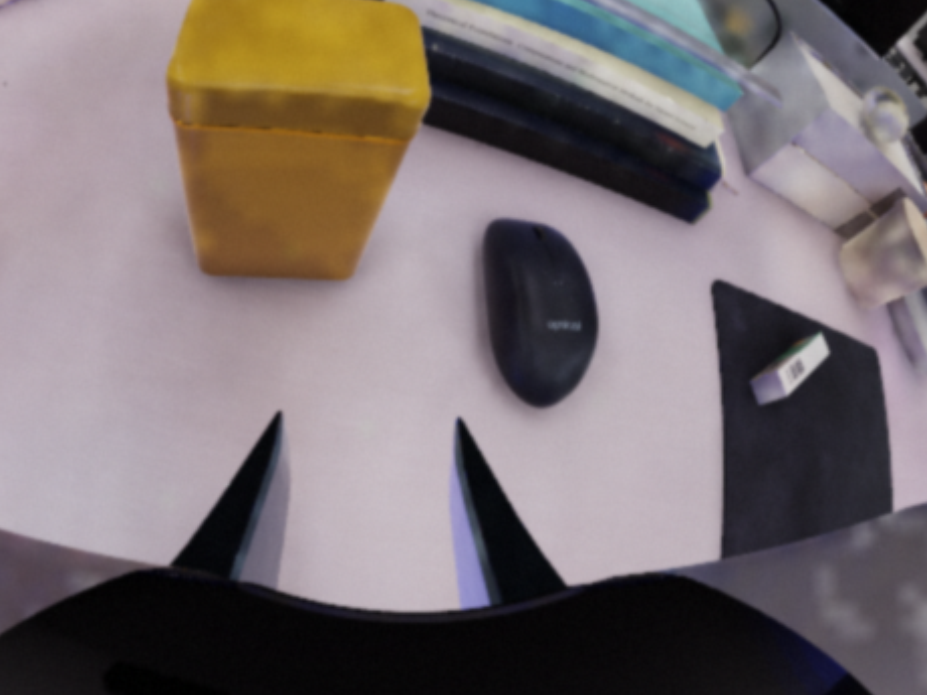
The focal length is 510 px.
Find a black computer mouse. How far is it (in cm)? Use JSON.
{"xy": [535, 343], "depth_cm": 23.9}
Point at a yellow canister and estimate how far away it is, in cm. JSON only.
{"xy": [275, 206], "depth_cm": 19.4}
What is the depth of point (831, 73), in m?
0.370
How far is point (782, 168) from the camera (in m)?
0.386
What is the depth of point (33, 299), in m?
0.215
